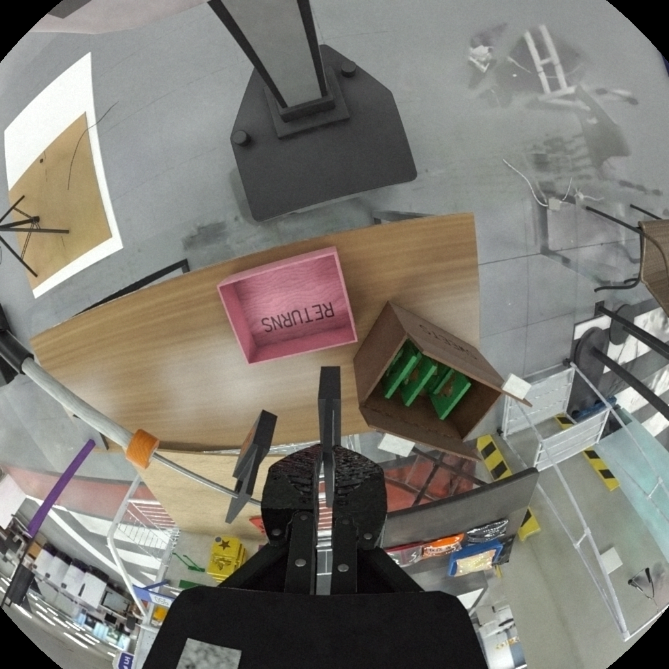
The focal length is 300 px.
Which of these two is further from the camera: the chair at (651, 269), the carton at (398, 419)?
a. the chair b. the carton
a
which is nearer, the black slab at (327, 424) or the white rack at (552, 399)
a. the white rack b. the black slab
b
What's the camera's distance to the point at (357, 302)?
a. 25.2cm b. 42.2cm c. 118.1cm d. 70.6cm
b
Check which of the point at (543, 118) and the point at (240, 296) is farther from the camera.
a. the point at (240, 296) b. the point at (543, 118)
b
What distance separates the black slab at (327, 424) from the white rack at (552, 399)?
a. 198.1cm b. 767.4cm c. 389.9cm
a
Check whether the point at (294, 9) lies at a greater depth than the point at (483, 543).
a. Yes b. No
b
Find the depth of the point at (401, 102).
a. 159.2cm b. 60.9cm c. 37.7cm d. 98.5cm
d
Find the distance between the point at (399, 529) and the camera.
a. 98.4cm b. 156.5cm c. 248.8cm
a
